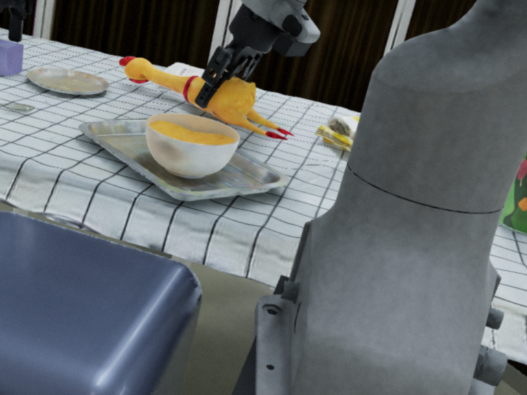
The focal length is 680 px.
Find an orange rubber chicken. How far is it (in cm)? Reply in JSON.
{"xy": [235, 102], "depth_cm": 106.8}
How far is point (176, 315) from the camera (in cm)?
49.8
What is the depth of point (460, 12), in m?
1.598
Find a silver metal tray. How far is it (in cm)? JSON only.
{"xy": [247, 175], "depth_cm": 86.1}
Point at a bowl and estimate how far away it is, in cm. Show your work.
Pixel: (169, 148)
Edge pixels: (146, 139), (233, 153)
Size in pixels = sqrt((233 - 146)**2 + (153 - 139)**2) = 88 px
Real size ~ 10.3 cm
Distance = focal length * real size / size in pixels = 680 * 10.3 / 88 = 79.6 cm
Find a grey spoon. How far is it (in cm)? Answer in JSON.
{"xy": [29, 108], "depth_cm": 94.9}
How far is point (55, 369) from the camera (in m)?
0.407
